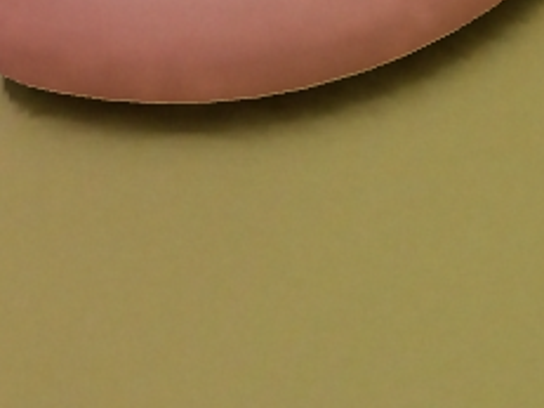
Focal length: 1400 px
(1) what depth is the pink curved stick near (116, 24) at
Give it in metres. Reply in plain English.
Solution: The camera is 0.14m from the pink curved stick near (116, 24).
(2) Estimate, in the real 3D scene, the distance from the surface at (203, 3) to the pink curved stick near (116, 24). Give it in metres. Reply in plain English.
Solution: Around 0.01m.
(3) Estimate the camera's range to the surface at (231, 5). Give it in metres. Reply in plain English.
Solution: Roughly 0.14m.
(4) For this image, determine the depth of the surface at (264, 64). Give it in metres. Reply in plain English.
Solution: That's 0.15m.
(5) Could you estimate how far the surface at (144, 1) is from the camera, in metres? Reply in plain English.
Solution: The surface at (144, 1) sits about 0.14m away.
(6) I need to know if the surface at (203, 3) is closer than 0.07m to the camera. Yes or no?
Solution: no
